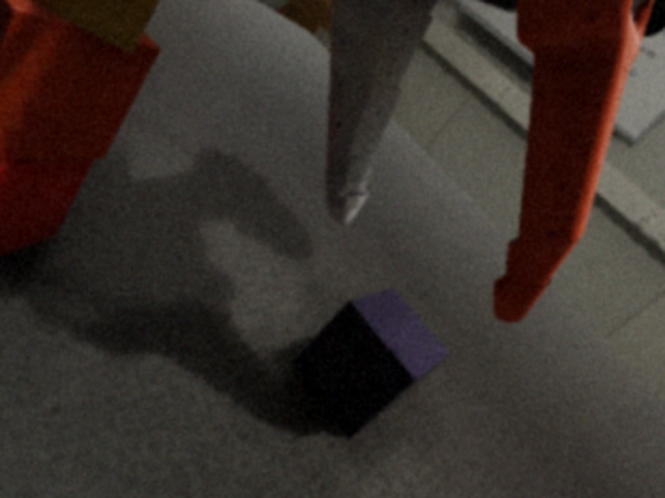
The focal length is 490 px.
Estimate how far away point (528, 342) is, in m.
0.302
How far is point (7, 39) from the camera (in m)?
0.077
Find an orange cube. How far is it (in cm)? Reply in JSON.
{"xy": [28, 71], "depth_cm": 8.4}
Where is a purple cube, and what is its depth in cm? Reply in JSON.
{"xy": [344, 365], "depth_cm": 14.0}
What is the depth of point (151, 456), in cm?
10.1
